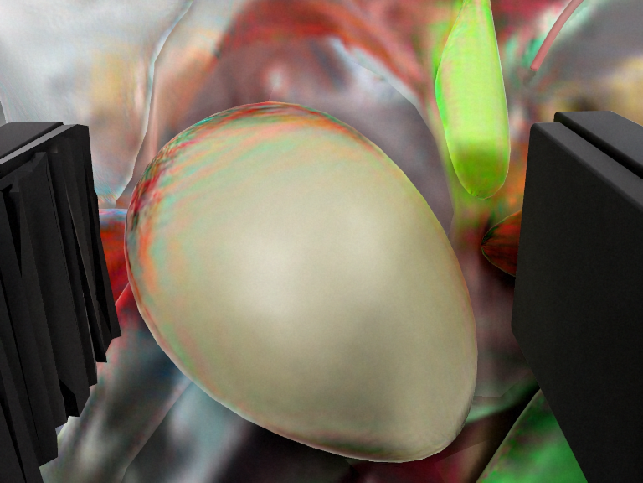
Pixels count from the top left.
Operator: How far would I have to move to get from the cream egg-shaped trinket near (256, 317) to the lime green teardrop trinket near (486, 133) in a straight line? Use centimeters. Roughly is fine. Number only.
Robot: 5
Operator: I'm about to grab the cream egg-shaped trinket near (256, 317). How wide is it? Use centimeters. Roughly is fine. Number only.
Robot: 5
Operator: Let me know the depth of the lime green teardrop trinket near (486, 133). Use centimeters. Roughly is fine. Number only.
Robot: 10
